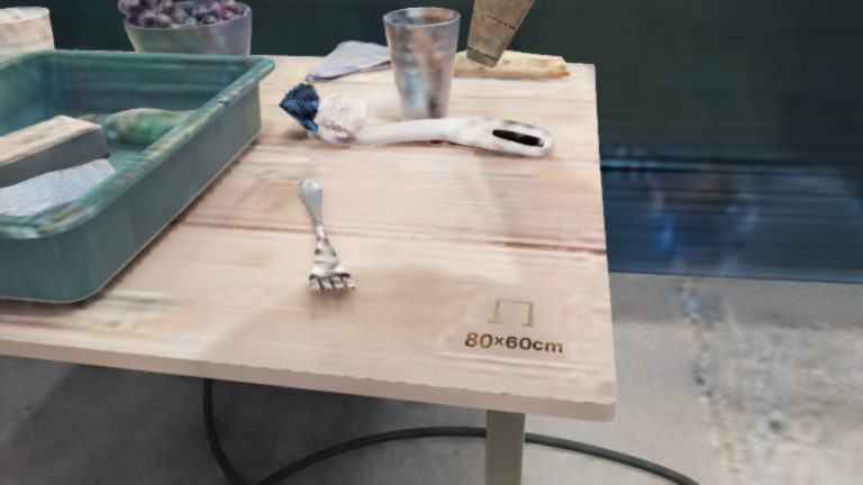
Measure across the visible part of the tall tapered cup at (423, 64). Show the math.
True size ≈ 6.0 cm
Endpoints: (391, 64), (453, 64)
Apparent size = 453 − 391 = 62 px
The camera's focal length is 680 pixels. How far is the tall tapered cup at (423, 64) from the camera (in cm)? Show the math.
Depth = focal length × true size / apparent size = 680 × 6.0 / 62 = 65.8 cm
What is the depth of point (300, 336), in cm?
40.6
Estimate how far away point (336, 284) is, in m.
0.431
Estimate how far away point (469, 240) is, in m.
0.495
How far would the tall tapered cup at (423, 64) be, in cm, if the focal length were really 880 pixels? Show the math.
Depth = focal length × true size / apparent size = 880 × 6.0 / 62 = 85.2 cm
